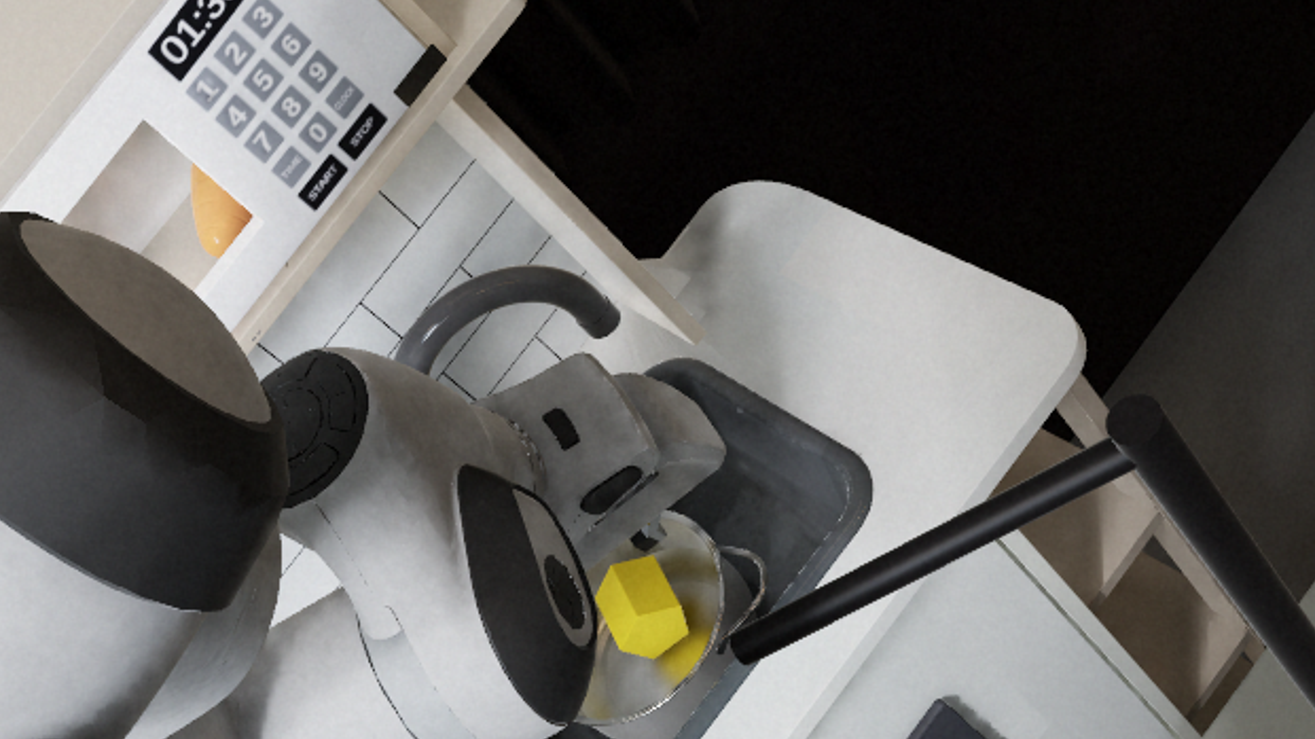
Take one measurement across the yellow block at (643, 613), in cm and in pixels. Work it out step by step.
Actual size: about 5.3 cm
Edges: (618, 563), (662, 651)
Apparent size = sqrt((662 - 618)^2 + (651 - 563)^2) = 98 px
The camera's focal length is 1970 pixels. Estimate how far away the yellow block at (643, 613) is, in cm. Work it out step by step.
Distance = focal length * actual size / apparent size = 1970 * 5.3 / 98 = 106.5 cm
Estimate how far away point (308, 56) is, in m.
0.83
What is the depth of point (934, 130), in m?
1.81
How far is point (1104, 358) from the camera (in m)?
1.59
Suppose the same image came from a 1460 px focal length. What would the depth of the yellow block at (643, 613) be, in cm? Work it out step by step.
Distance = focal length * actual size / apparent size = 1460 * 5.3 / 98 = 79.0 cm
